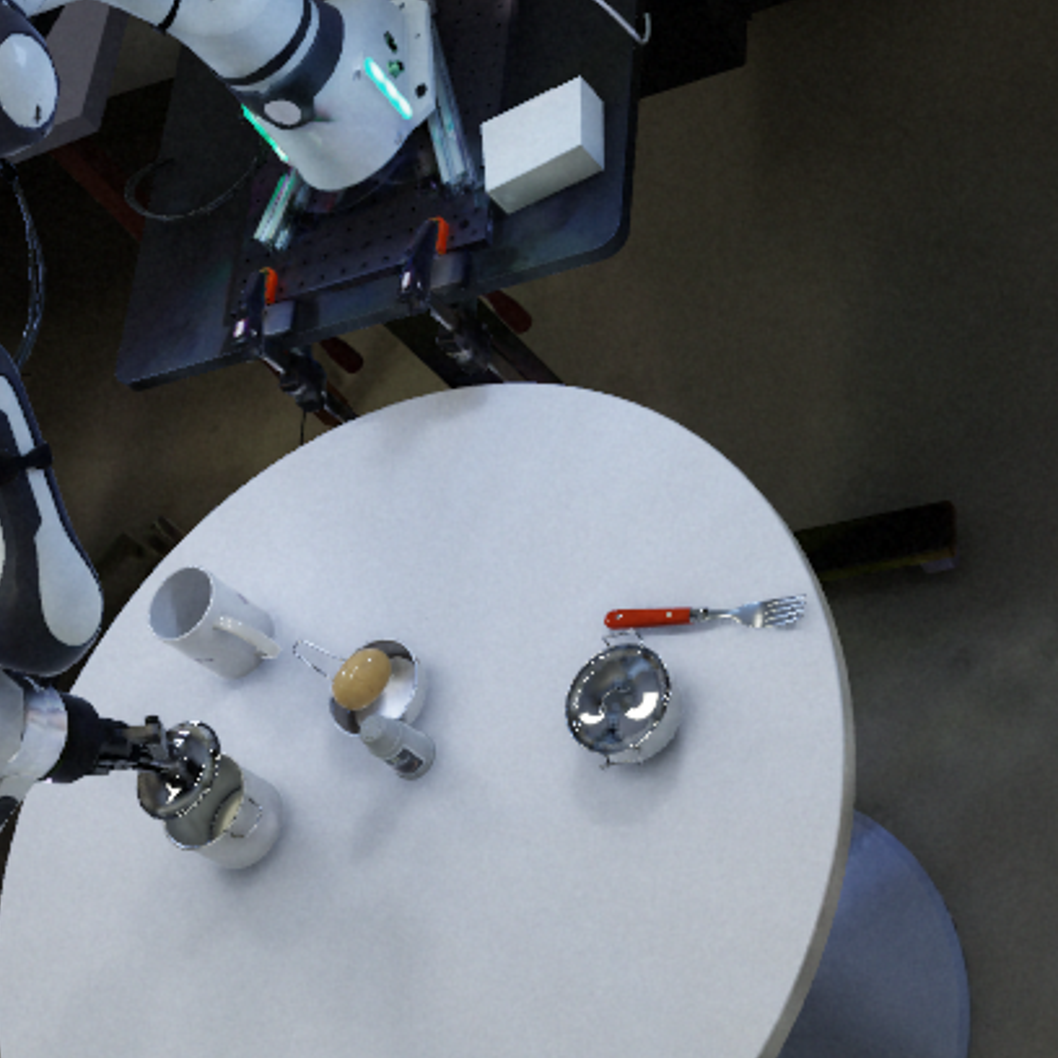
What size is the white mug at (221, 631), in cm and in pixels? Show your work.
True size ~ 12.5 cm
Endpoints: (158, 587), (264, 661)
Size in the image = sqrt((264 - 158)**2 + (661 - 587)**2) = 129 px
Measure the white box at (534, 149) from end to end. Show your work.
True size ~ 12.4 cm
Endpoints: (484, 173), (604, 117)
Size in the image = sqrt((604 - 484)**2 + (173 - 117)**2) = 132 px
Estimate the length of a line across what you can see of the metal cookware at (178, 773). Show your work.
True size ~ 9.3 cm
Endpoints: (149, 813), (212, 729)
Size in the image = sqrt((212 - 149)**2 + (813 - 729)**2) = 105 px
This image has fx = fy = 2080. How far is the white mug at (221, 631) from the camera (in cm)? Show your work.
Depth = focal length * true size / size in the image = 2080 * 12.5 / 129 = 201.6 cm
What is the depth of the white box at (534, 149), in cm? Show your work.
Depth = focal length * true size / size in the image = 2080 * 12.4 / 132 = 195.4 cm
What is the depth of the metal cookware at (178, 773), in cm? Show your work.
Depth = focal length * true size / size in the image = 2080 * 9.3 / 105 = 184.2 cm
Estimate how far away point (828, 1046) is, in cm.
234.5
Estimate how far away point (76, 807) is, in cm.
209.5
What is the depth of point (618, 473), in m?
1.917
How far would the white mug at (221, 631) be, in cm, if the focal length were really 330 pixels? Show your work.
Depth = focal length * true size / size in the image = 330 * 12.5 / 129 = 32.0 cm
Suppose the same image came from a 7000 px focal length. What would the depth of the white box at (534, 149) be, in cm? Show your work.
Depth = focal length * true size / size in the image = 7000 * 12.4 / 132 = 657.6 cm
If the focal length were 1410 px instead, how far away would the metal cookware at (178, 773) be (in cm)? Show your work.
Depth = focal length * true size / size in the image = 1410 * 9.3 / 105 = 124.9 cm
